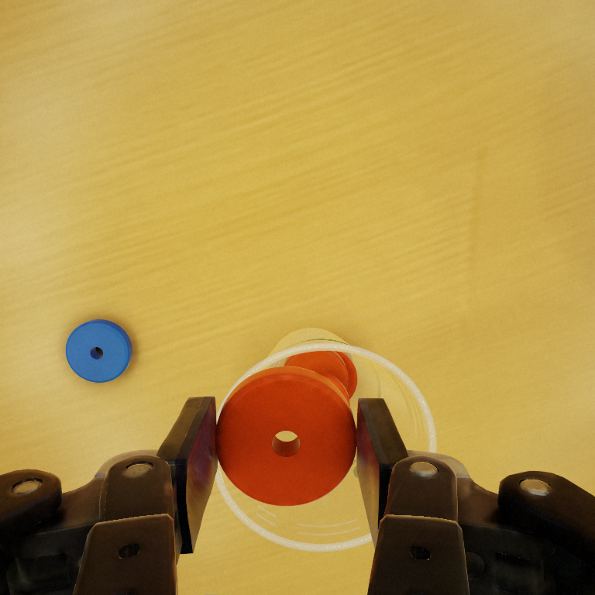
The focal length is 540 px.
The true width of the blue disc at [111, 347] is 4 cm.
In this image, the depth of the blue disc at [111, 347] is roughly 32 cm.
